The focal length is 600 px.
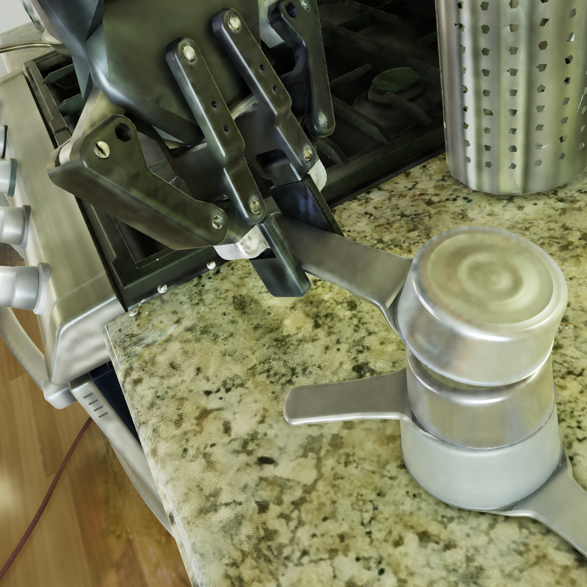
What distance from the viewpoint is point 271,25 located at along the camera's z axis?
24.4cm

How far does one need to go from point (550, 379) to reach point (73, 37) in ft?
0.78

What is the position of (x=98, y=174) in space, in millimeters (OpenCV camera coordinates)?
(-59, -36, 182)

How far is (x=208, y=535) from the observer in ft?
1.09

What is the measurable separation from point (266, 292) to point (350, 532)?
0.21 meters

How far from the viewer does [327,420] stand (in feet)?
1.02

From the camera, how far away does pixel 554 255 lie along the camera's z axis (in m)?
0.43

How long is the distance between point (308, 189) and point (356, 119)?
1.214 ft

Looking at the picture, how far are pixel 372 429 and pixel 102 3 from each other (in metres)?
0.27

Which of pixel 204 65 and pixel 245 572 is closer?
pixel 204 65

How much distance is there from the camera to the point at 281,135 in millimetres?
237

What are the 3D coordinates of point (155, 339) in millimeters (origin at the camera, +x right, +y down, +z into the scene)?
(-108, 36, 466)

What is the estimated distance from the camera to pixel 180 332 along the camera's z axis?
465 millimetres

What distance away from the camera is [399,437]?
0.35 m

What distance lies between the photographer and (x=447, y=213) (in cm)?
49.3

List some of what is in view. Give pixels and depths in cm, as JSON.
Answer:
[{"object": "large steel measuring cup", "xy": [534, 480], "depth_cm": 29.7}, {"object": "stove knob", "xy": [15, 288], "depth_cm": 53.4}, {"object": "small steel measuring cup", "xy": [454, 322], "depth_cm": 19.7}]

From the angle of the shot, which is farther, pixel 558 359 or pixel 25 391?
pixel 25 391

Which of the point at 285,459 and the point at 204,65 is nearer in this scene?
the point at 204,65
